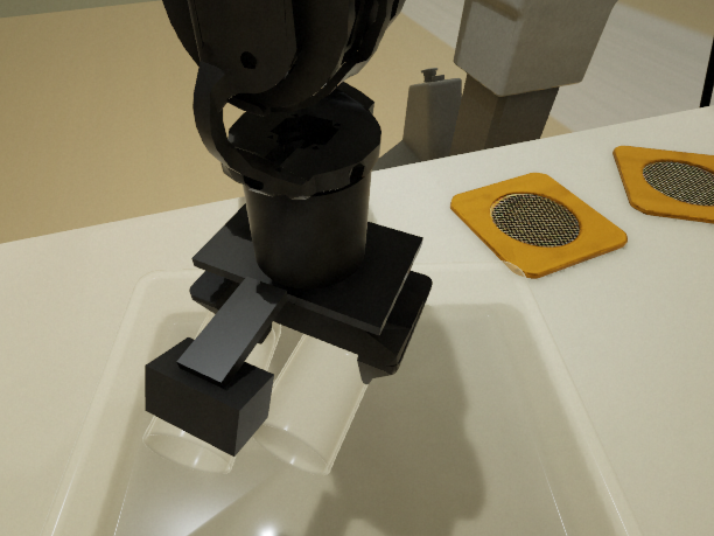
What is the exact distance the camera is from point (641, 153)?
23.84 inches

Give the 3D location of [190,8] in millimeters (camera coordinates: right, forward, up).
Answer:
(-47, 117, 73)

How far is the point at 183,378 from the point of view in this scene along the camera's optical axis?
0.497ft

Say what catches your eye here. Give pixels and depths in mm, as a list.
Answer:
- wooden coaster (704, 187): 560 mm

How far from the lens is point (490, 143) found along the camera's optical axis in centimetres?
80.5

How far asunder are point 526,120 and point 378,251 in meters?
0.69

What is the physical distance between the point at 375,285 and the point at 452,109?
0.93 metres

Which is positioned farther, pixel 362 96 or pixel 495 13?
pixel 495 13

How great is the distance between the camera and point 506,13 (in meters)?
0.65

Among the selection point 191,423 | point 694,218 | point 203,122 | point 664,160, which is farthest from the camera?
point 664,160

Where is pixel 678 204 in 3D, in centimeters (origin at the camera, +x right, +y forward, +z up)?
(37.1, 52.9, 7.3)

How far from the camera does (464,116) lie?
849 millimetres

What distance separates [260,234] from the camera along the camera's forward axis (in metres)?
0.19

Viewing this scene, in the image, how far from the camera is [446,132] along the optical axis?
1.04 metres

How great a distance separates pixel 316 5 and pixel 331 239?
9.1cm

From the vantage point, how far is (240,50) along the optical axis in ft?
0.38

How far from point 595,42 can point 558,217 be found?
38.4 cm

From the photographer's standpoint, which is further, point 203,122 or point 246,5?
point 203,122
